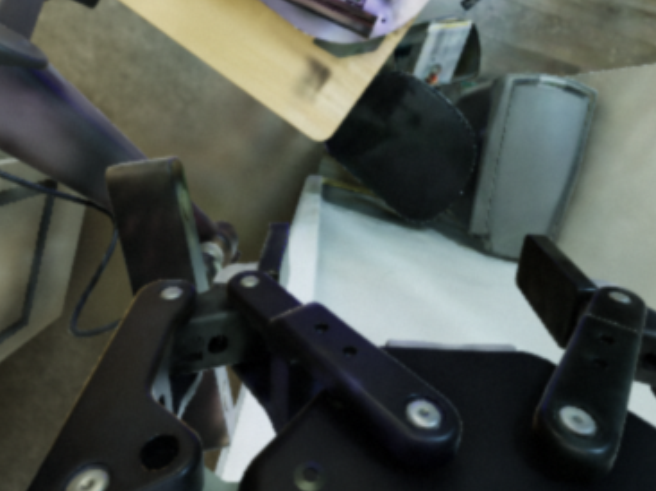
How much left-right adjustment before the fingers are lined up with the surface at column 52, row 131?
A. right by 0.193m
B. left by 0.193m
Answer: B.
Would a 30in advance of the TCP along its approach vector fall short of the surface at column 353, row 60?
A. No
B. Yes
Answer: A.
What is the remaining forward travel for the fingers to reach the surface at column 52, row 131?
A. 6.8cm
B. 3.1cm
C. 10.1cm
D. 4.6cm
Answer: C.
